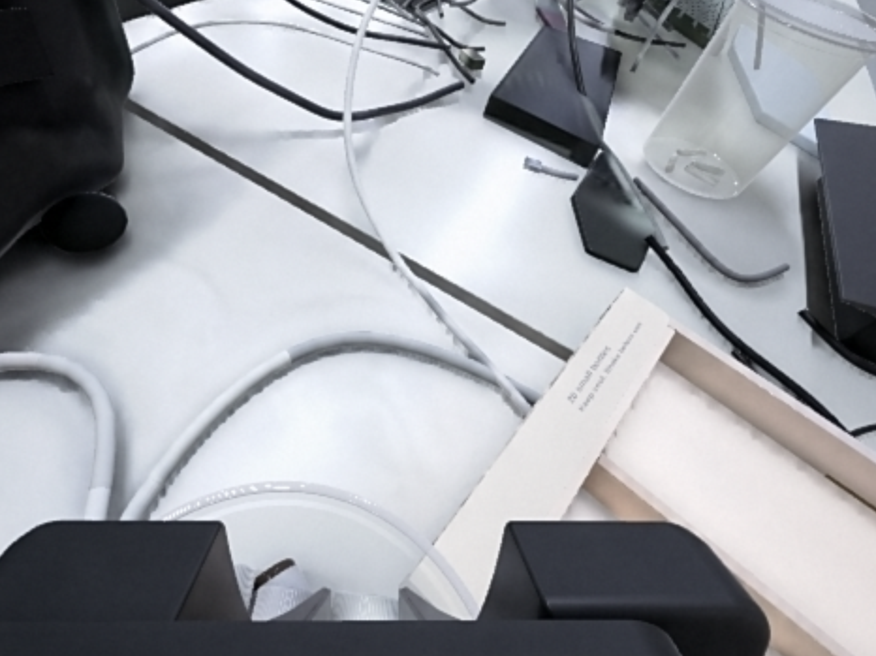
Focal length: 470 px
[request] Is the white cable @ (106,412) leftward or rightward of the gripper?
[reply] left
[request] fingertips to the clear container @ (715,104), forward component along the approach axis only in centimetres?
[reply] 28.7
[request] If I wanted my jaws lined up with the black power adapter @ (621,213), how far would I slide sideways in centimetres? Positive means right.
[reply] 19.9
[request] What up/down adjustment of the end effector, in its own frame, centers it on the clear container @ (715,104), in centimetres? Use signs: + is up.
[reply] 15.9
